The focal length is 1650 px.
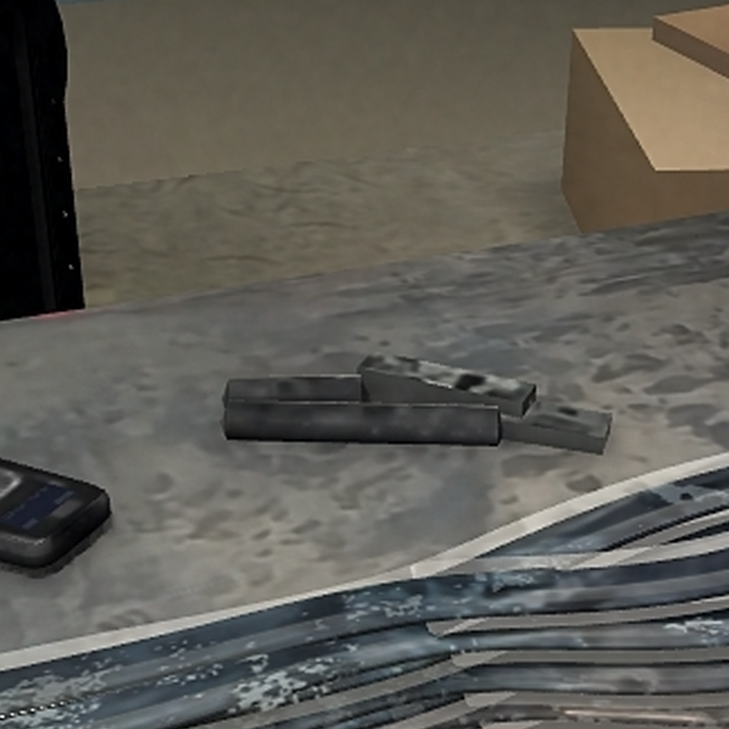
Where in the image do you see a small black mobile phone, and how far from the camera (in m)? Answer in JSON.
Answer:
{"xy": [12, 519], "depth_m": 0.628}

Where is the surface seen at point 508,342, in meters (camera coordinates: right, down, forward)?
(0.068, -0.011, 0.779)

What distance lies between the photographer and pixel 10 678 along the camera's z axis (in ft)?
1.81

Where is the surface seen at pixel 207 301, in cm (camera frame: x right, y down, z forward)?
(-7.6, -3.0, 81.1)

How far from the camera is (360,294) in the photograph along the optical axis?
0.82 meters

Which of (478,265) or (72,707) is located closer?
(72,707)

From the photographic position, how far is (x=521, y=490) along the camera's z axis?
67.2 centimetres

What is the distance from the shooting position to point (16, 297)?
1201 mm

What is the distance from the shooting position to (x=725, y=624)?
0.57 meters

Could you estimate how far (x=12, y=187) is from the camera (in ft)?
3.82

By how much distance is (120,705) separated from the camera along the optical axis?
1.763 feet

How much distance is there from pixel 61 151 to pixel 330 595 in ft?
2.04

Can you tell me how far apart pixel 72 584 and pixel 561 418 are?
8.61 inches

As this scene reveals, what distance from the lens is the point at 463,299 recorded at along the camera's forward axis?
81.6 cm

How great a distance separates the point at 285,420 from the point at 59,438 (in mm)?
95

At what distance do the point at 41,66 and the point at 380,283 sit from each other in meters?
0.38
